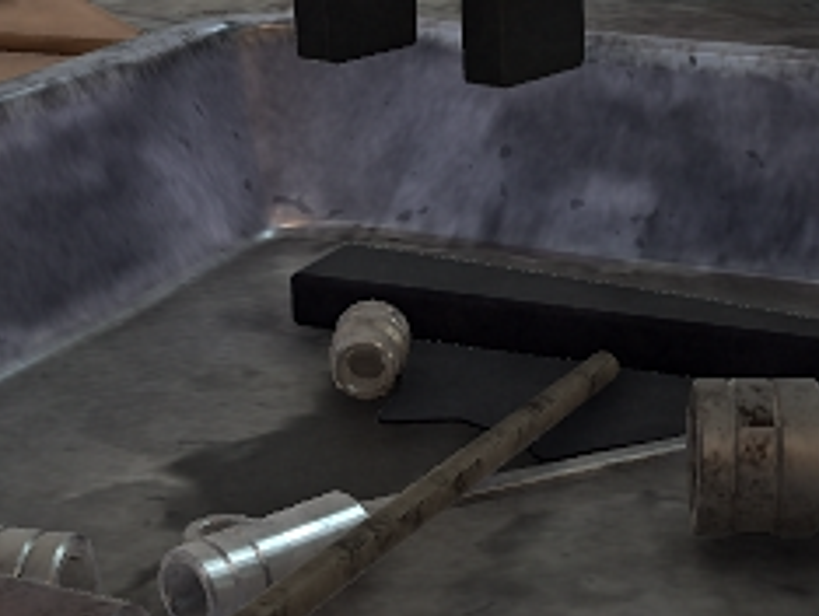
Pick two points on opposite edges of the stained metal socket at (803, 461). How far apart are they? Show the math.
Real size ≈ 3.0 cm
Edge pixels: (803, 378), (803, 535)
Size in pixels = 535 - 378 = 157 px
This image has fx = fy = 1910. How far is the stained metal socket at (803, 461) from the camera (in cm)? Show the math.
Depth = focal length * real size / size in pixels = 1910 * 3.0 / 157 = 36.5 cm
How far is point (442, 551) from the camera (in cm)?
37.3
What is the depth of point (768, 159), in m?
0.510
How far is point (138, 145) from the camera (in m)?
0.502
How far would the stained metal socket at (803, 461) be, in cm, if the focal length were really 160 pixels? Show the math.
Depth = focal length * real size / size in pixels = 160 * 3.0 / 157 = 3.1 cm
